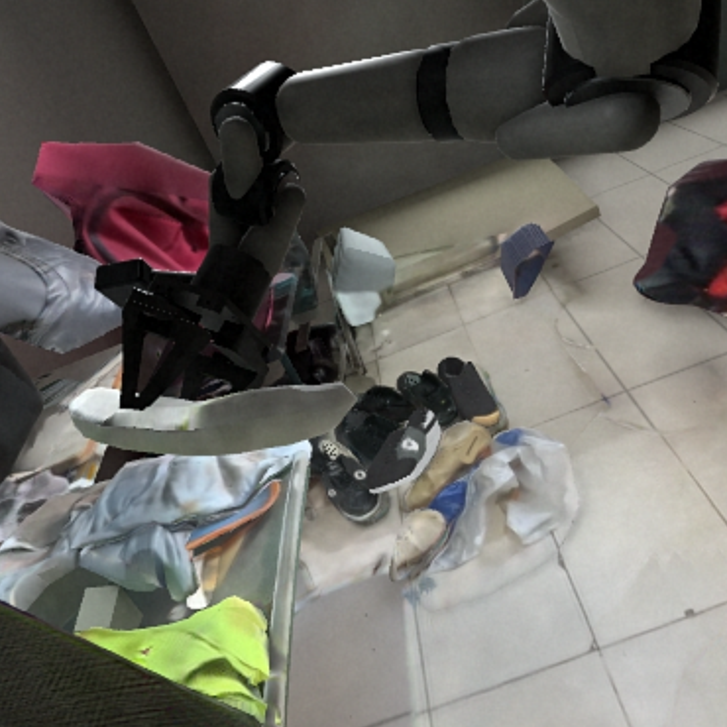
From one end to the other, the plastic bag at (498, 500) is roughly 42 centimeters.
